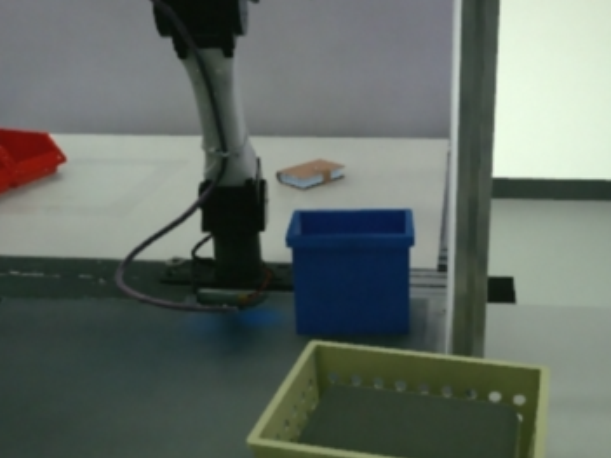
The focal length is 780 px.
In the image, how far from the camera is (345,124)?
1.793 metres

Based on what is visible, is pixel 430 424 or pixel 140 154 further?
pixel 140 154

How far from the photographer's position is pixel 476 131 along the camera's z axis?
2.126ft

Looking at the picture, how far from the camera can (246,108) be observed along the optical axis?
1.831m

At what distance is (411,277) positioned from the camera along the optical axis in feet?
3.389

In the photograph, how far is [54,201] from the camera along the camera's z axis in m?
1.403

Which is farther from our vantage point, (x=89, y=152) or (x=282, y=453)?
(x=89, y=152)

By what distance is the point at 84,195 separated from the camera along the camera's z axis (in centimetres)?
142.3

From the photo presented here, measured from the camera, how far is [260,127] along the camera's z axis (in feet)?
6.052

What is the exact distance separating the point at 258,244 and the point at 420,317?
9.52 inches

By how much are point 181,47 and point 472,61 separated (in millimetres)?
363

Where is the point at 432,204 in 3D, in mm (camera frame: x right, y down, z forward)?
(213, -41, 1295)

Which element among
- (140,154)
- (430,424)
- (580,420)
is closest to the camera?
(430,424)

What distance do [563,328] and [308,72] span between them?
1.038 m

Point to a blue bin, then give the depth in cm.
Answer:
[375,258], 84.9 cm

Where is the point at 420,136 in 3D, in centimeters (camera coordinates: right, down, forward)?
(26.2, -21.0, 176.1)

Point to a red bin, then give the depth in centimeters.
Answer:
(21, 145), 157.3 centimeters

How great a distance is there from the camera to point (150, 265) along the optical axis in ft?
3.656

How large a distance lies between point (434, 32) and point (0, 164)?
2.951 feet
